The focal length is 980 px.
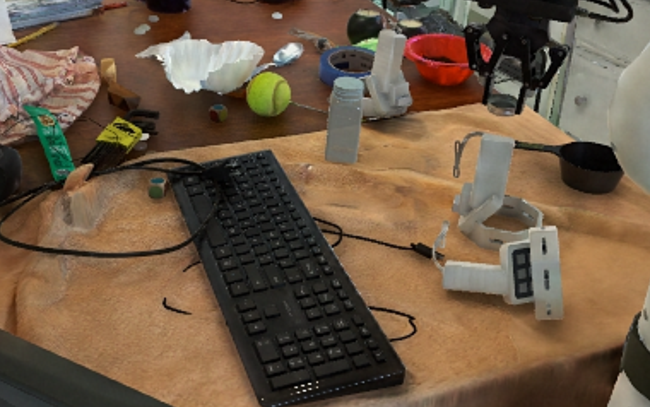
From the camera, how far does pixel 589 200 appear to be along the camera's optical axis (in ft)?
4.07

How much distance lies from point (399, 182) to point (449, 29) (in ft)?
6.15

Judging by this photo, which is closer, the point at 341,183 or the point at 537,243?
the point at 537,243

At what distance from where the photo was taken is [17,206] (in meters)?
1.11

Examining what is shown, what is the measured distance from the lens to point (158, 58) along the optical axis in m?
1.58

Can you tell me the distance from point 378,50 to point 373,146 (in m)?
0.16

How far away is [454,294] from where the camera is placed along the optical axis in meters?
1.04

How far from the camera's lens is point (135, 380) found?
2.947 ft

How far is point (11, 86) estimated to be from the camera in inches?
53.76

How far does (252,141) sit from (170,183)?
17.3 centimetres

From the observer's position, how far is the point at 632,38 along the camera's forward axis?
2707 mm

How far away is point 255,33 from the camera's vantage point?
67.76 inches

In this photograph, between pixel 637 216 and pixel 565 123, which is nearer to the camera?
pixel 637 216

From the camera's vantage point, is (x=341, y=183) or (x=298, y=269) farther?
(x=341, y=183)

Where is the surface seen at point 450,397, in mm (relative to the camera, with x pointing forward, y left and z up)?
(915, -118, -182)

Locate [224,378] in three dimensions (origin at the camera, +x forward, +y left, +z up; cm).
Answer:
(90.6, 9.2, -16.2)

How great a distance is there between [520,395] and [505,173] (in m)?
0.27

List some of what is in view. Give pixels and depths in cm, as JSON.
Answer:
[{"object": "light grey plastic gadget", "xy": [387, 82], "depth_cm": 141.3}, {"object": "black keyboard", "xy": [310, 342], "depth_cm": 92.8}]
